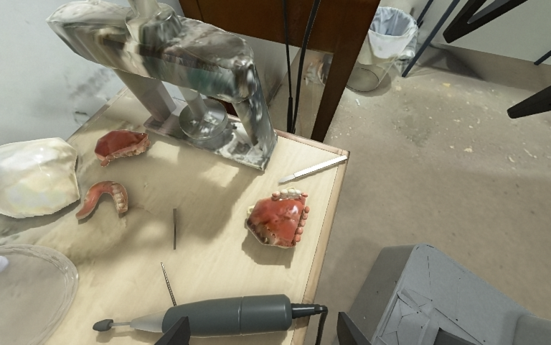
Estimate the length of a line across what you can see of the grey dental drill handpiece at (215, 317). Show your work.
True size ≈ 18.8 cm
Edges: (92, 328), (314, 309)
Size in the image = sqrt((314 - 92)^2 + (328 - 309)^2) = 223 px
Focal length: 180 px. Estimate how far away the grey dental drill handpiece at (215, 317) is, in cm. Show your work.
Depth = focal length * true size / size in the image = 180 * 18.8 / 223 = 15.2 cm
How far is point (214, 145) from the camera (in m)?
0.23
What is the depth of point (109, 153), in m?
0.22
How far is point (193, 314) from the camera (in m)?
0.15
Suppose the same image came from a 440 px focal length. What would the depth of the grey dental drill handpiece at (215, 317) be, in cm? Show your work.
Depth = focal length * true size / size in the image = 440 * 18.8 / 223 = 37.1 cm
